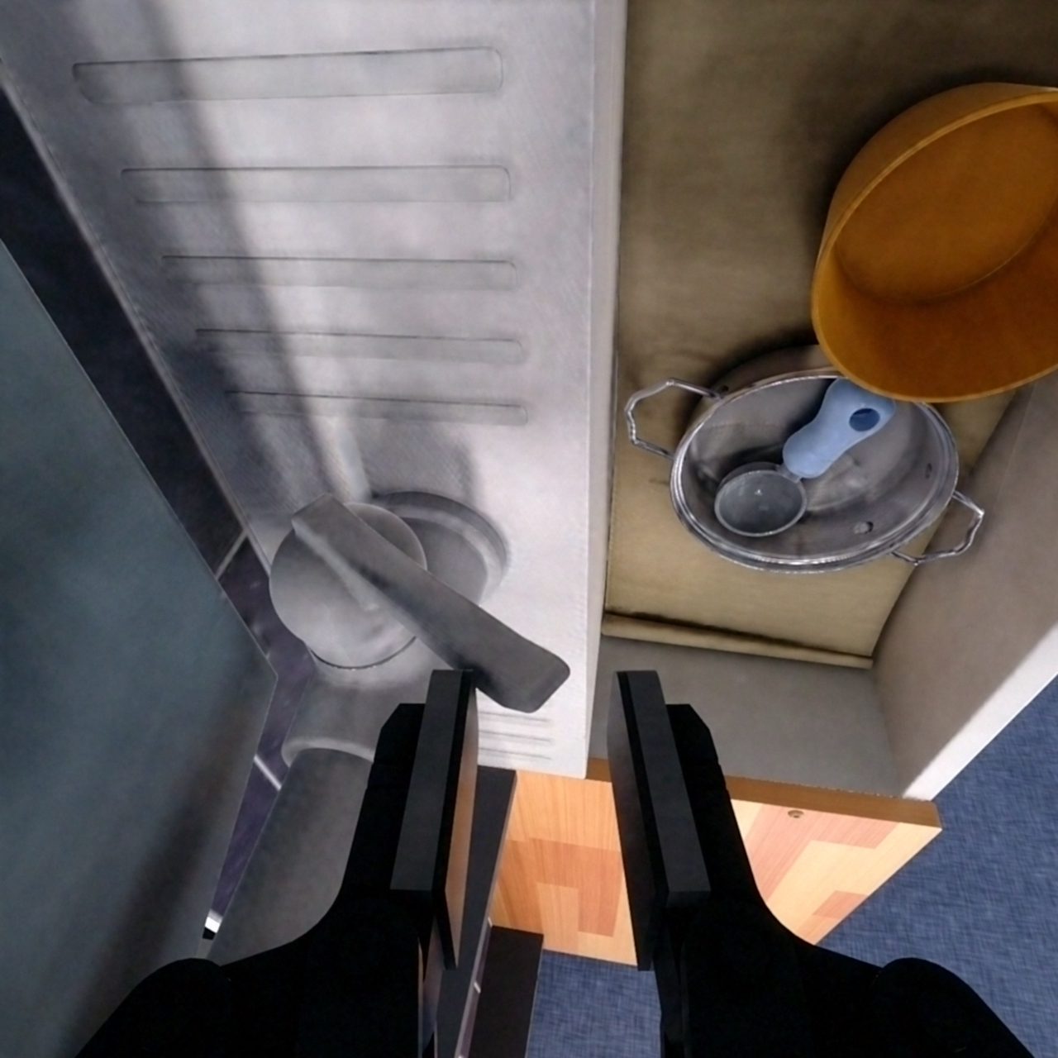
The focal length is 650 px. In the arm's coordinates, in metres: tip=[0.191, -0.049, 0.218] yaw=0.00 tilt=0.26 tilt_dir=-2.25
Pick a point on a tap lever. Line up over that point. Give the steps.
Tap lever: at (356, 574)
Spot straight below the gripper: (626, 217)
Offset right in the picture ≈ -0.041 m
Offset up in the picture ≈ 0.003 m
Picture right, in the arm's axes = (cos(yaw), sin(yaw)) = (cos(0.00), sin(0.00)) = (1.000, 0.000)
Picture up, in the arm's axes = (-sin(yaw), cos(yaw)) = (0.000, 1.000)
Move = offset right · picture right + offset up · picture up = -0.041 · (1.000, 0.000) + 0.003 · (0.000, 1.000) = (-0.041, 0.003) m
Goal = tip + move = (0.191, -0.049) + (-0.041, 0.003) = (0.150, -0.046) m
Distance to move = √((-0.041)² + 0.003²) = 0.041 m
Lined up to begin with (within 0.02 m)? 0.041 ≥ 0.02, so no
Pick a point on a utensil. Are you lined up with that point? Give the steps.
Utensil: at (844, 415)
Spot straight below the gripper: (626, 217)
Offset right in the picture ≈ 0.085 m
Offset up in the picture ≈ -0.036 m
Picture right, in the arm's axes = (cos(yaw), sin(yaw)) = (cos(0.00), sin(0.00)) = (1.000, 0.000)
Picture up, in the arm's axes = (-sin(yaw), cos(yaw)) = (0.000, 1.000)
Move = offset right · picture right + offset up · picture up = 0.085 · (1.000, 0.000) + (-0.036) · (0.000, 1.000) = (0.085, -0.036) m
Goal = tip + move = (0.191, -0.049) + (0.085, -0.036) = (0.276, -0.085) m
Distance to move = √(0.085² + (-0.036)²) = 0.092 m
Lined up (within 0.02 m)? 0.092 ≥ 0.02, so no
